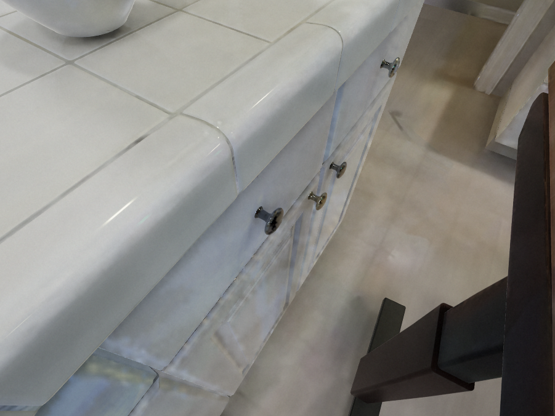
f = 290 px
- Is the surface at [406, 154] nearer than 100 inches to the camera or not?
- yes
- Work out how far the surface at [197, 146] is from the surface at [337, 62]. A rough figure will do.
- 7 inches
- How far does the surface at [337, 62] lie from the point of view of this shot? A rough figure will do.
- 10 inches
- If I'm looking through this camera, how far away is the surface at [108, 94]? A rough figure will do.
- 8 inches
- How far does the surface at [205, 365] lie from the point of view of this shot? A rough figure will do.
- 16 inches
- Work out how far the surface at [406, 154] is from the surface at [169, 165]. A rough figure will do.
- 59 inches
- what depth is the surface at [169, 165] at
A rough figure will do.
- 6 inches
